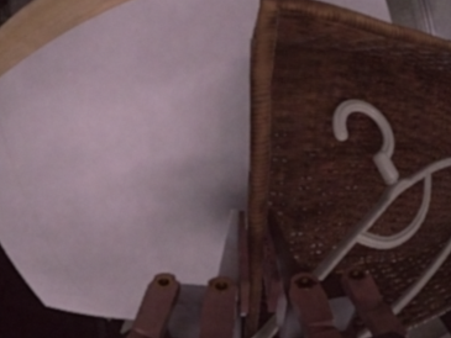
How much farther forward along the gripper's pointing direction is the plastic clothes hanger at 361,236 than the fingertips, in cm? Digits only.
=> 1.8
Using the camera on the wrist, should the hand be nudged up or down to point right at the plastic clothes hanger at 361,236?
=> down
Need the left-right offset of the plastic clothes hanger at 361,236 wrt the fingertips. (Unit: cm) Digits only. Positive means right.
=> 8.2
